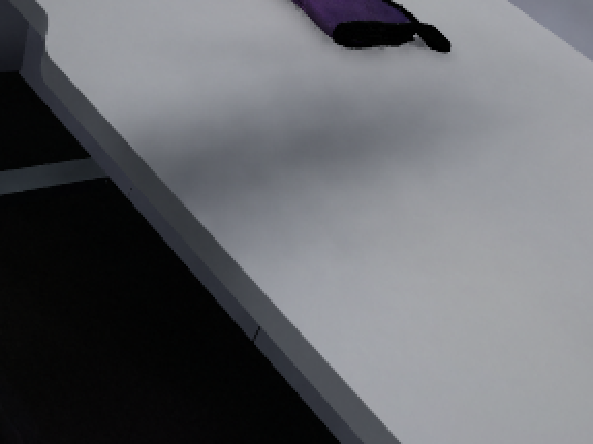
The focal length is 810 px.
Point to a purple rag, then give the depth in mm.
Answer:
[368,17], 669 mm

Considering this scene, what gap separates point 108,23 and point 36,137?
3.921 ft

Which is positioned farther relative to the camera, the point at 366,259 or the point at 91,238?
the point at 91,238

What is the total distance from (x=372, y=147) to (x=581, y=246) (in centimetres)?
15.6

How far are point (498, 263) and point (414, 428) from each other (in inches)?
6.28

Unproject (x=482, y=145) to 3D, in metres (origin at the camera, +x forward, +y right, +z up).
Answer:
(0.597, 0.139, 0.057)

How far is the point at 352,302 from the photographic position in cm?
40.5

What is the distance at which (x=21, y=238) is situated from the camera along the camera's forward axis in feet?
4.719

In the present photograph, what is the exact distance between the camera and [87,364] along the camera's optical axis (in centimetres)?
127.4

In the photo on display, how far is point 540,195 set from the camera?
1.862 ft

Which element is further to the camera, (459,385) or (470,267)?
(470,267)

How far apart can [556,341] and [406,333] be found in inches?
3.84

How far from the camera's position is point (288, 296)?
15.48 inches

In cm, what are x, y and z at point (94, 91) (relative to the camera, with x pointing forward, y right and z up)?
(47.4, -11.4, 7.4)

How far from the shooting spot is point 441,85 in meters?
0.657

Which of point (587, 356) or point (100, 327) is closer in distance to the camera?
point (587, 356)

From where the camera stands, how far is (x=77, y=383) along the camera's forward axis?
1242mm

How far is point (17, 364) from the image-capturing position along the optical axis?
1.234 m
